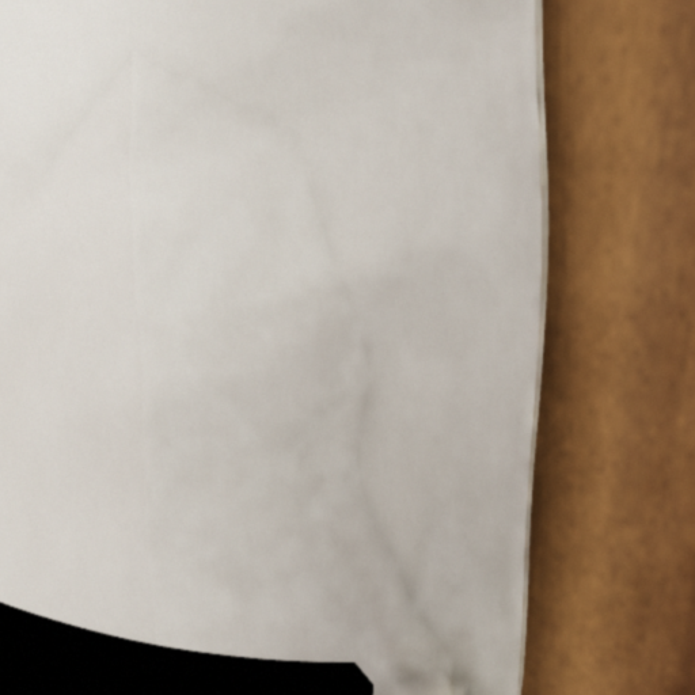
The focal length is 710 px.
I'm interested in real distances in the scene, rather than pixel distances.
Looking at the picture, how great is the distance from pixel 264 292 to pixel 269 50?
3.1cm

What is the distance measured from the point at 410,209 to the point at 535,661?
6.7cm

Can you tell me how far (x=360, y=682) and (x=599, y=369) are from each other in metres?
0.077

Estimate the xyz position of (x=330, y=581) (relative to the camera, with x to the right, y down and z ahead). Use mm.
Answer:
(-2, 32, 105)

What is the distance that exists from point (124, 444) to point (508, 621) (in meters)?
0.059

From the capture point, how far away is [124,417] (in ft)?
0.353

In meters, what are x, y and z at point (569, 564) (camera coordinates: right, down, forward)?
(0.030, 0.028, 0.099)

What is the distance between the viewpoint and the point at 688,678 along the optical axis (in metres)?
0.098

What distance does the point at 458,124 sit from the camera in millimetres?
77

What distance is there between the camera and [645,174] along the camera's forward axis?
7.7cm

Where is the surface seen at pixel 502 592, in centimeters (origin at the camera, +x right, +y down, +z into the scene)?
(2.0, 3.1, 9.8)

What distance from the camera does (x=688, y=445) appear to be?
0.087 m

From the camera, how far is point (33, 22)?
91 mm

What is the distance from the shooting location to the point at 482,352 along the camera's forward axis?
0.087 metres

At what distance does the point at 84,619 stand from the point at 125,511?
0.087 feet

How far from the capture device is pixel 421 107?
78 millimetres

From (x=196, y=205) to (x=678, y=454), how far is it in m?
0.068

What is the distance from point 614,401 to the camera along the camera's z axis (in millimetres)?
89
